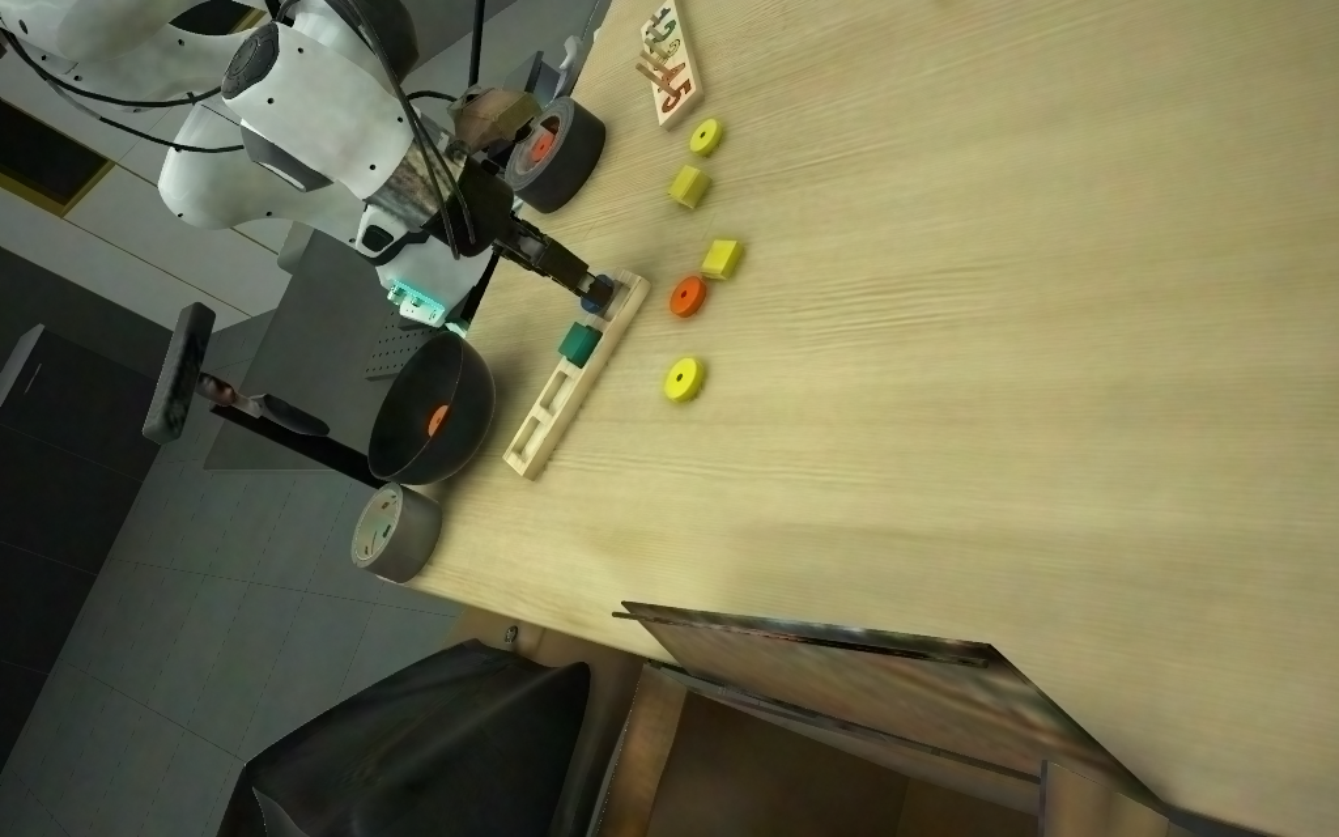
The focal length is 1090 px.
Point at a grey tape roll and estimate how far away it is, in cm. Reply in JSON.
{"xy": [415, 530], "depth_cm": 108.8}
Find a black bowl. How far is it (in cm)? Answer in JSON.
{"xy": [432, 462], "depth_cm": 108.1}
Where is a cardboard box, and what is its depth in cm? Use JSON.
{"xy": [974, 697], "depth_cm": 50.3}
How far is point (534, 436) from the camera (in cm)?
104.5
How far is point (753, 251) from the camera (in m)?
0.910
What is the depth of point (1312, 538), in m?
0.482
